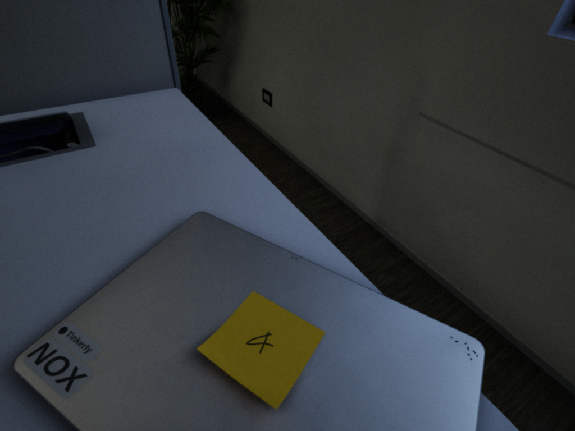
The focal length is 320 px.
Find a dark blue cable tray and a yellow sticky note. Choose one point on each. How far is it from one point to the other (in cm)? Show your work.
Dark blue cable tray: at (12, 145), depth ≈ 57.9 cm
Yellow sticky note: at (259, 352), depth ≈ 25.8 cm
Difference in the image plane ≈ 53.1 cm
Depth difference = 57.9 - 25.8 = 32.1 cm
Distance = sqrt(difference in the image plane^2 + depth difference^2) = sqrt(53.1^2 + 32.1^2) = 62.0 cm
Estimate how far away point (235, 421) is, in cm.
22.3
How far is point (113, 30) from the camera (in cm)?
61.3
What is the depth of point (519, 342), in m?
1.191
